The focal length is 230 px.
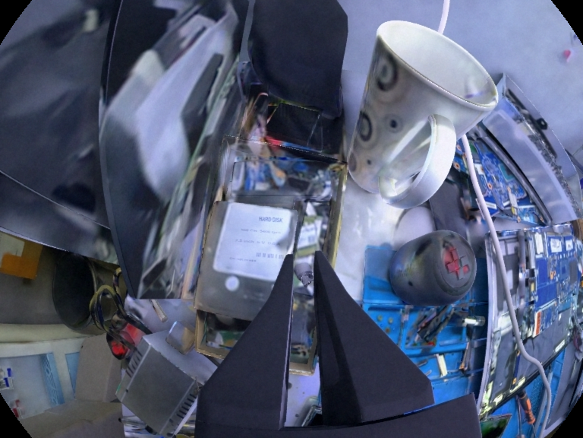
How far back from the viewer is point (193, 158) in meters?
0.167

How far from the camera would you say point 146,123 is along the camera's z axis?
3.95 inches

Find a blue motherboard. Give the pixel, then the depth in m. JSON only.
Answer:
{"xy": [549, 266], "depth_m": 0.161}

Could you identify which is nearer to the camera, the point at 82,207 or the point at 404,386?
the point at 404,386

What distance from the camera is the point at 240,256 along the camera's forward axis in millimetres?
170

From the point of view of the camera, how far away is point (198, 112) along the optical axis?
0.157 metres

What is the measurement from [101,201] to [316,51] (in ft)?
0.701

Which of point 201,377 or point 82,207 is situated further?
point 201,377

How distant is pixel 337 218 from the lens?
0.643 feet

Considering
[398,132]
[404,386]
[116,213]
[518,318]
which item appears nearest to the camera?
[404,386]

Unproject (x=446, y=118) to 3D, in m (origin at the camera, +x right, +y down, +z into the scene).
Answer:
(0.085, -0.055, 0.100)

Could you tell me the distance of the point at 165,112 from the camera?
0.375ft

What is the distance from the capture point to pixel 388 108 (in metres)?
0.124

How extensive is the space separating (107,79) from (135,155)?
43 mm

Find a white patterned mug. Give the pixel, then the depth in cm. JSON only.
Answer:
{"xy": [425, 115], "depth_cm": 10.8}

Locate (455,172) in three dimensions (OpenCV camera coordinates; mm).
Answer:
(206, -58, 238)

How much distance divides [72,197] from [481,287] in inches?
14.25

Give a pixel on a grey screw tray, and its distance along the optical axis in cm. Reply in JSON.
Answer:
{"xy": [503, 129], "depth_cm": 19.3}

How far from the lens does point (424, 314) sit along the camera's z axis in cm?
19.2

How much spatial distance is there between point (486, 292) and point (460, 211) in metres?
0.102
